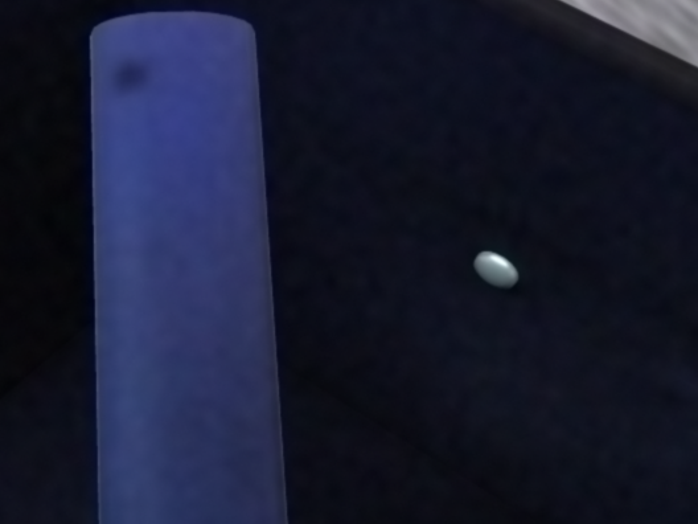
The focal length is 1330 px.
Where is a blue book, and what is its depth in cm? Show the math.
Pixel: (159, 269)
Edges: (97, 483), (283, 480)
Size in the image = sqrt((283 - 97)**2 + (483 - 480)**2) = 186 px
Actual size ~ 1.9 cm
Depth = focal length * actual size / size in the image = 1330 * 1.9 / 186 = 13.6 cm
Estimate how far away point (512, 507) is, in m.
0.38
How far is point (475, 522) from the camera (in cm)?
38.0
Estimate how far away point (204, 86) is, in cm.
14.9
